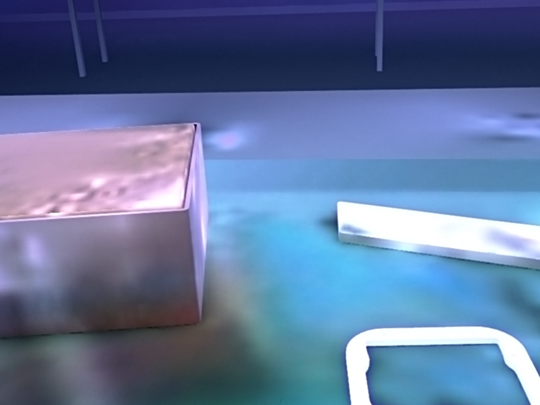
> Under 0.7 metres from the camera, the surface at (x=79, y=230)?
Yes.
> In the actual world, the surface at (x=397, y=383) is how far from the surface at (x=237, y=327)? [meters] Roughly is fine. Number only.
0.09
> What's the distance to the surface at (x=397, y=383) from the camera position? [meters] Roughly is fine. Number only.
0.32
